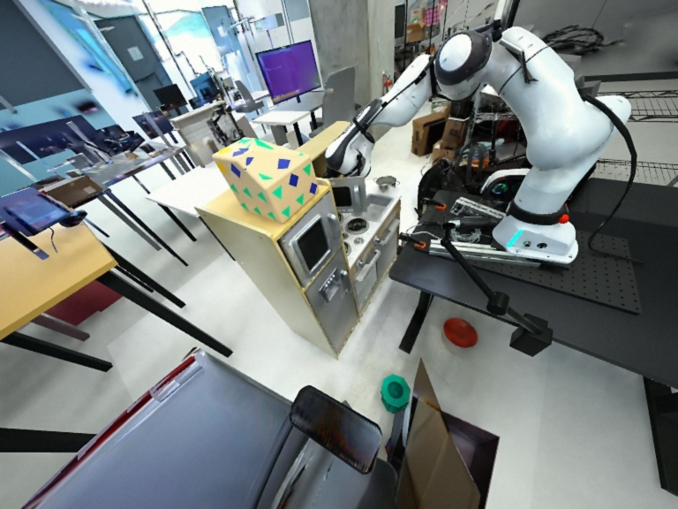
> Which one is farther, camera-wise: the red plate at pixel (467, 333) or the tote bag at pixel (452, 185)? Answer in a sentence.
The tote bag is the more distant one.
> Which one is farther, camera-wise: the packing carton at pixel (422, 475) or the green octagonal holder at pixel (392, 393)? Answer in a sentence.
The green octagonal holder is the more distant one.
> Which one is farther, camera-wise: the fridge door at pixel (336, 301) or the appliance door at pixel (312, 228)? Answer in a sentence.
The fridge door is the more distant one.
